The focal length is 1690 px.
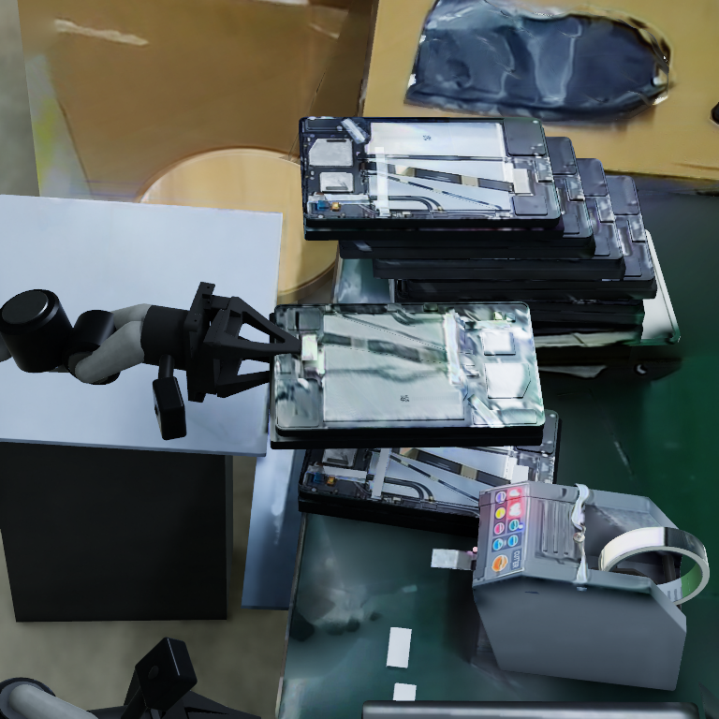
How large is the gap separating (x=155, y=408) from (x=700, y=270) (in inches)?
27.72

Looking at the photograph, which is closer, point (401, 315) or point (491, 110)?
point (401, 315)

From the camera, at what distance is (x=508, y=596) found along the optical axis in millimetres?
1453

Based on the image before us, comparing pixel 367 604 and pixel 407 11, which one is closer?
pixel 367 604

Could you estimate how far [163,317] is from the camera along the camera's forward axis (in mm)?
1568

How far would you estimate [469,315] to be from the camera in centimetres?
160.0

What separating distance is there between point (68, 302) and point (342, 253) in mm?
512

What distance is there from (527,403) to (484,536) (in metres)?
0.133

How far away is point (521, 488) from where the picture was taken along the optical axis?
150.1 centimetres

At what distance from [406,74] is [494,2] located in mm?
201

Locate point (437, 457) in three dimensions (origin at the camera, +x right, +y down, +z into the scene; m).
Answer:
(0.077, 0.096, 1.656)

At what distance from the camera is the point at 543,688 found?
4.978 ft

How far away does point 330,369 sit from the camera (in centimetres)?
154.8

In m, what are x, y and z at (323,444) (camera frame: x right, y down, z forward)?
(-0.032, 0.076, 1.515)

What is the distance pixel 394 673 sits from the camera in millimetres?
1520

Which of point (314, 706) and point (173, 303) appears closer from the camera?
point (314, 706)

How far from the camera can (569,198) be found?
1.648 meters
